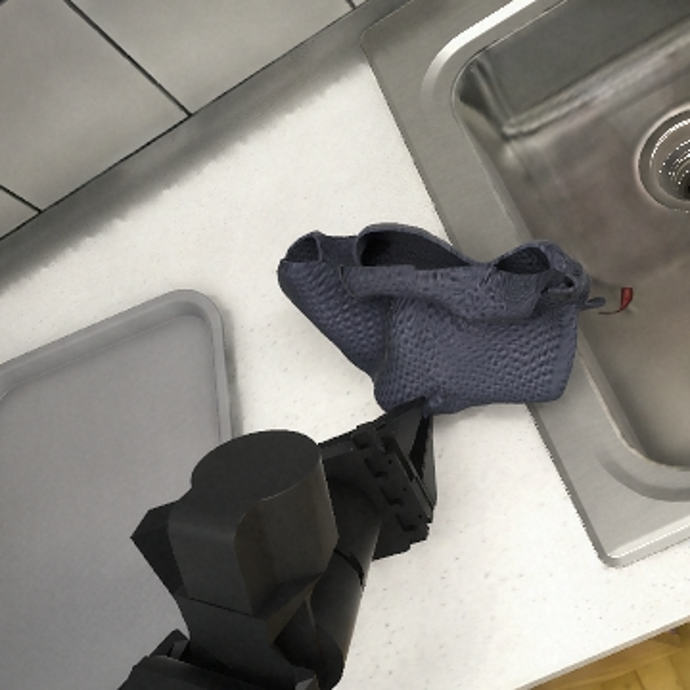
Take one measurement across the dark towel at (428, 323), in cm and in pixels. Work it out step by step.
Actual size ≈ 19.6 cm
Endpoints: (297, 308), (576, 340)
Size in the image = √((576 − 297)² + (340 − 308)²) = 281 px
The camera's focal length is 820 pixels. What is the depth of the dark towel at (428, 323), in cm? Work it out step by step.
Distance from the camera = focal length × actual size / size in the image = 820 × 19.6 / 281 = 57.2 cm
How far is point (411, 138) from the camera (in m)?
0.720
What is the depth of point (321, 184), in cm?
74.9
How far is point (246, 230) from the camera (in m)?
0.766
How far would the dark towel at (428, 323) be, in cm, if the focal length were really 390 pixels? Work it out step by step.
Distance from the camera = focal length × actual size / size in the image = 390 × 19.6 / 281 = 27.2 cm
